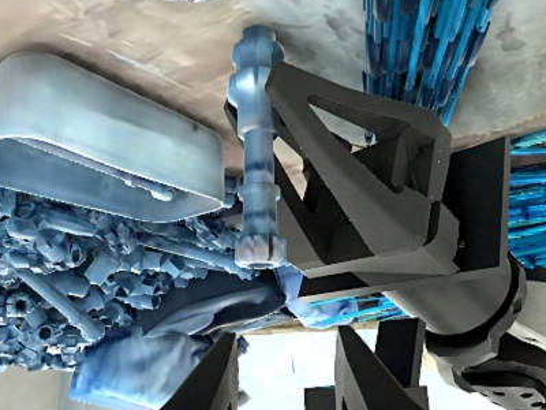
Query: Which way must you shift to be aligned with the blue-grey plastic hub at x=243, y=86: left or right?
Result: Left.
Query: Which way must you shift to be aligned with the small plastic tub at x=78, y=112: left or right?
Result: Left.
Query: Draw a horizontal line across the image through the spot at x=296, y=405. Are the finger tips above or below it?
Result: Above.
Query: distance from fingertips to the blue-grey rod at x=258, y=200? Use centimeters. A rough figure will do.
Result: 7 centimeters.
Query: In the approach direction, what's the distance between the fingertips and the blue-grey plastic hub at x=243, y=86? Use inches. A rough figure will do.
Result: 4 inches.
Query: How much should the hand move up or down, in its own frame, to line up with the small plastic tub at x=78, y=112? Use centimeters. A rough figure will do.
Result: 2 centimeters up.
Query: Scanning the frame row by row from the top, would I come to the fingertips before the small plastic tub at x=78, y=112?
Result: No.
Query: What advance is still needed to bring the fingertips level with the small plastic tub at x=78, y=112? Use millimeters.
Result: 112 millimeters.
